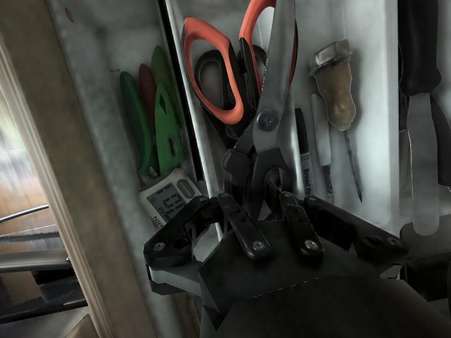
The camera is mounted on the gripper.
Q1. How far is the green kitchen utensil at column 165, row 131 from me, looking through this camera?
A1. ~6.6 in.

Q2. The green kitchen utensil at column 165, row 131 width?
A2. ~1.0 in.

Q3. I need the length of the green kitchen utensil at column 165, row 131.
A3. ~3.7 in.

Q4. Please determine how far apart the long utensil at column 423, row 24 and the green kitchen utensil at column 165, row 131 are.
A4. ~11.0 in.

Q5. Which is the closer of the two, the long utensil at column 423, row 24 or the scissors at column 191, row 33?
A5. The scissors.

